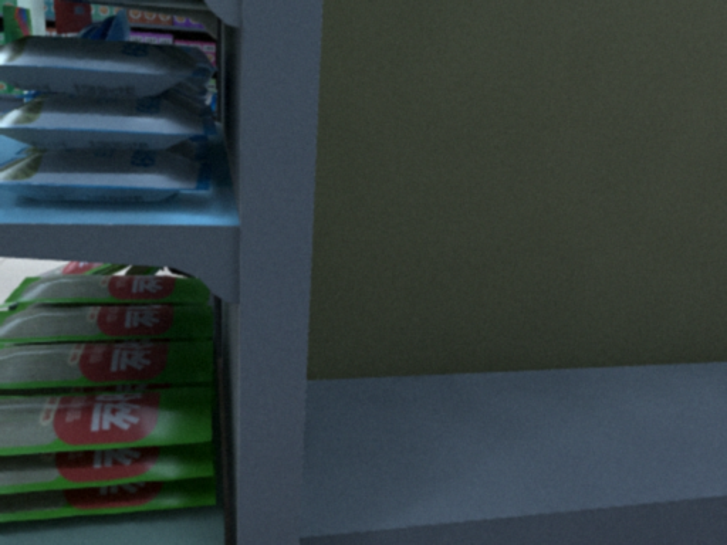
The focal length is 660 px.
camera-to-spot at (7, 125) distance ... 561 mm
depth reading for the bags at pixel (138, 114) ... 601 mm
the spot at (100, 466)/the spot at (129, 285) farther from lens ... the spot at (129, 285)
direct distance the bags at pixel (138, 114)–the spot at (74, 4) ... 887 mm
the spot at (74, 4) range from camera ... 1310 mm
point-to-point distance the spot at (129, 285)–the spot at (100, 466) ... 471 mm
the spot at (88, 385) camera depth ... 850 mm
